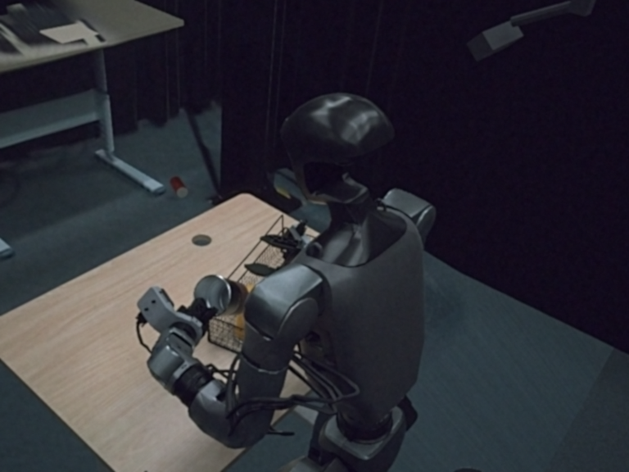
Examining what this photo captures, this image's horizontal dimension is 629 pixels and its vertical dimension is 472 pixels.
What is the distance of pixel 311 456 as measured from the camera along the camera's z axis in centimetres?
137.2

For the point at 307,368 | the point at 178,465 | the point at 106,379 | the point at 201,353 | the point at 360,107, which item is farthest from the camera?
the point at 201,353

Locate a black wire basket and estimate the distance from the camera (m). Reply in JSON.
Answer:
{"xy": [209, 332], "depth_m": 1.280}

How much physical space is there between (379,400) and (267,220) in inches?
34.03

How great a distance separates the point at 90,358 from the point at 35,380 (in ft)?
0.349

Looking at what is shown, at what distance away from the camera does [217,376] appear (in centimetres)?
122.5

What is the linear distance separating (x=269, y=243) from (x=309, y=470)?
0.413 meters

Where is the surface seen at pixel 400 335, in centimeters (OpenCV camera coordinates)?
(12.6, 14.5, 89.0)

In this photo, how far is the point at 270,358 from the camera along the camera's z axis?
0.770m

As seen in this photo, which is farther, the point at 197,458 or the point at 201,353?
the point at 201,353

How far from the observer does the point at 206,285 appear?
113.0 centimetres

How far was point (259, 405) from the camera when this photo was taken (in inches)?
30.47

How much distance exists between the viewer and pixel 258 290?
0.775 m

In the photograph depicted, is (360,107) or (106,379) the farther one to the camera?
(106,379)

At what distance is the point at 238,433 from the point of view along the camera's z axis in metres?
0.818

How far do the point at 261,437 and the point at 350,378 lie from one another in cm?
14.5

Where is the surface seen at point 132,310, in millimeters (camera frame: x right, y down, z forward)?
(-402, 165, 1346)

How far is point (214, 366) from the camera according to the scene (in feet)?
3.048
